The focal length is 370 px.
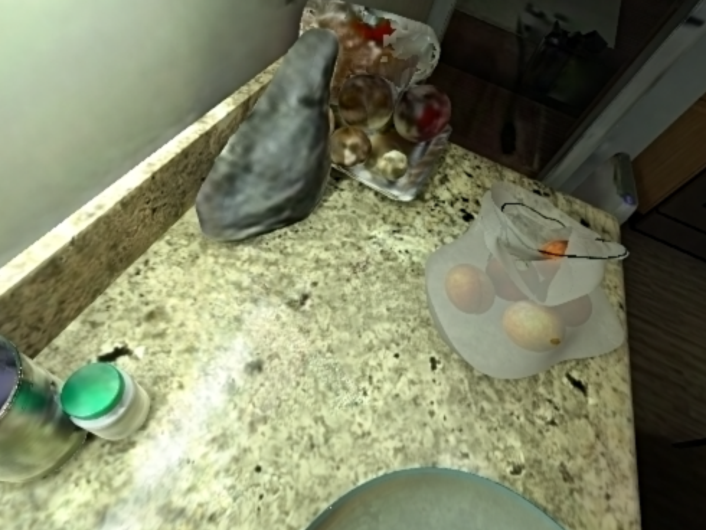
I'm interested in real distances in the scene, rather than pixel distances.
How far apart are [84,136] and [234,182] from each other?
15.1 cm

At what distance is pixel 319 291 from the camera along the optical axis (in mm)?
479

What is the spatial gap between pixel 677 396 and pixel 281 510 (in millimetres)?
1921

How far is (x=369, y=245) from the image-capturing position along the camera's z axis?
1.757ft

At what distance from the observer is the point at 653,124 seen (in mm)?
1656

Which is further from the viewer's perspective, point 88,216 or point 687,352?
point 687,352

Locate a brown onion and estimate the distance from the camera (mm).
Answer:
(363, 108), 596 mm

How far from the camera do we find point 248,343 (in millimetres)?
425

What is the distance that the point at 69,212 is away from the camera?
1.126 feet

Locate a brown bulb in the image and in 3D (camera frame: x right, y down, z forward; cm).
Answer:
[343,143], at (-1.6, -19.2, 55.5)

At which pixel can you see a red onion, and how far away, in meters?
(417, 107), 0.605 meters

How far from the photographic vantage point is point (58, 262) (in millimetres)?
336

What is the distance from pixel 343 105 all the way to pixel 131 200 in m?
0.380

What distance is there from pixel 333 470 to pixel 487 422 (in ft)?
0.601

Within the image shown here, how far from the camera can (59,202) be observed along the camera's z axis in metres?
0.327

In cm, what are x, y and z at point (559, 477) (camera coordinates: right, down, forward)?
(22.1, 22.6, 42.6)

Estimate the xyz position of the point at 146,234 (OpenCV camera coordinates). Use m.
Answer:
(-0.254, -0.040, 0.438)

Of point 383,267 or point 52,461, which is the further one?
point 383,267

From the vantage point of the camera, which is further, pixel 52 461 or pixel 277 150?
pixel 277 150

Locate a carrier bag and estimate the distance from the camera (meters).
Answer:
(479,319), 0.452 meters

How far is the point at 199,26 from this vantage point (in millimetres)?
375
